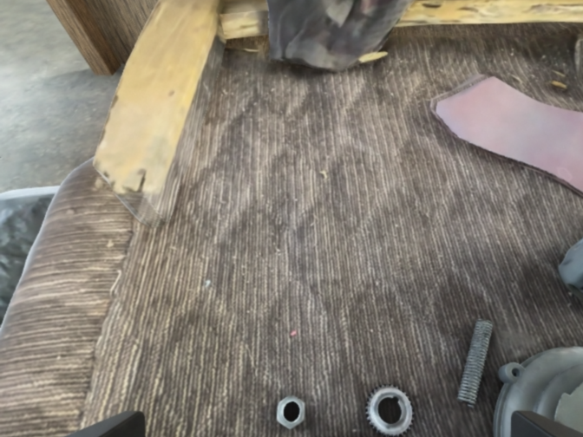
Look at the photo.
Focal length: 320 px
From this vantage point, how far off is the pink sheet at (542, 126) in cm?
about 34.5 cm
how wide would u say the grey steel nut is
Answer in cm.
about 2.0 cm
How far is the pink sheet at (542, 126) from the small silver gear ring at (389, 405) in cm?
about 32.7 cm
